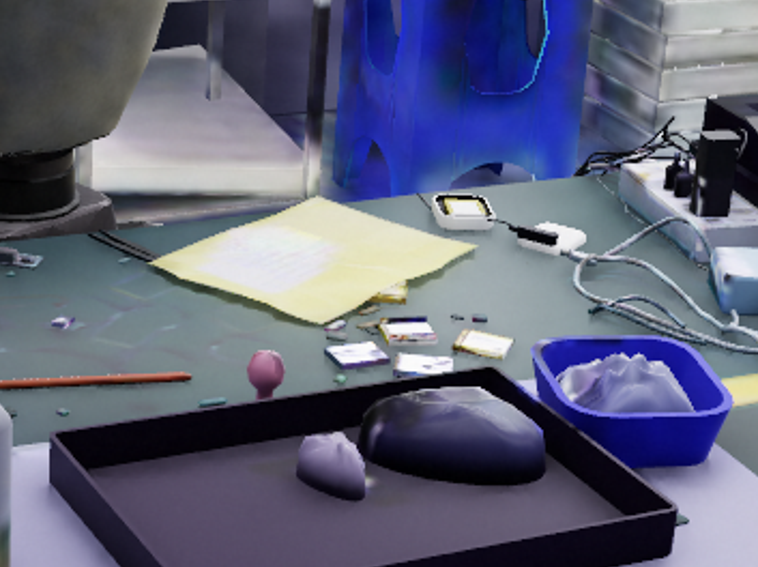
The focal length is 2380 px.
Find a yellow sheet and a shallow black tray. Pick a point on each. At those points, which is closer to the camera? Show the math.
Yellow sheet: pixel (312, 258), depth ≈ 163.8 cm
Shallow black tray: pixel (213, 512), depth ≈ 126.5 cm
Depths: 126.5 < 163.8
Answer: shallow black tray
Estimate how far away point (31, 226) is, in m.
1.74
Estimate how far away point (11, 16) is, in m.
1.61
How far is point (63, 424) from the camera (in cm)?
138.4
